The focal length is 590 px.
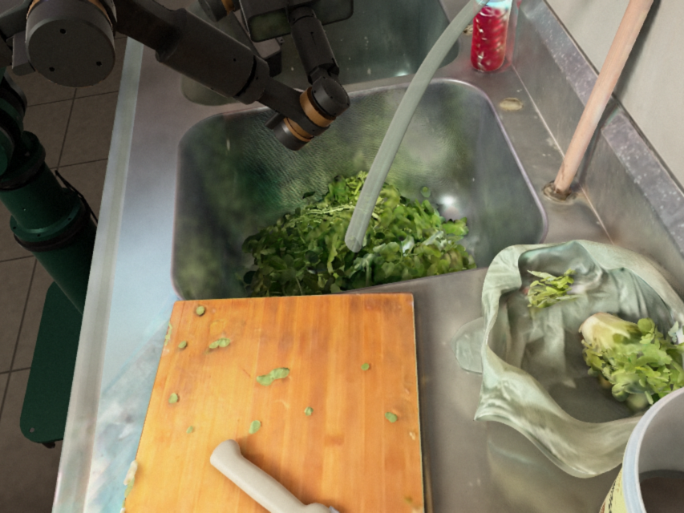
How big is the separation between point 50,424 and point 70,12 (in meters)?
1.162

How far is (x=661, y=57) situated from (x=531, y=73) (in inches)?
12.79

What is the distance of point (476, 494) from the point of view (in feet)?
1.882

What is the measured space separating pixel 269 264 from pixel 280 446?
1.725ft

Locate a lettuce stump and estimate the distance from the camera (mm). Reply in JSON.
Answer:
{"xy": [629, 361], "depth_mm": 575}

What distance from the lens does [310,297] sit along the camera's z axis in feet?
2.343

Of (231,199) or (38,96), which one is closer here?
(231,199)

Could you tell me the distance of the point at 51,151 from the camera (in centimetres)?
237.7

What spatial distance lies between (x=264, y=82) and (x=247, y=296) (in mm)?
505

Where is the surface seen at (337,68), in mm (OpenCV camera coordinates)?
(-6, -236, 739)

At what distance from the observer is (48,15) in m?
0.452

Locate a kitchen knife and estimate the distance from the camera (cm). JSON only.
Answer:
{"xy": [252, 483], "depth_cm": 56.2}

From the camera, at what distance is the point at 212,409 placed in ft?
2.082

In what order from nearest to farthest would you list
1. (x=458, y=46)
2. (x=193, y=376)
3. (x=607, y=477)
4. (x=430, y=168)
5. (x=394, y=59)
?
(x=607, y=477)
(x=193, y=376)
(x=458, y=46)
(x=430, y=168)
(x=394, y=59)

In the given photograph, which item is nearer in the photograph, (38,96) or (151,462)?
(151,462)

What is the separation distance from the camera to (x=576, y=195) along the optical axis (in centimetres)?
80.1

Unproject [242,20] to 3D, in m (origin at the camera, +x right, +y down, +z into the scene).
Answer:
(-0.183, -0.436, 1.088)

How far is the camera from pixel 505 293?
2.293 feet

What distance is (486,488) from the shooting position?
57.6 cm
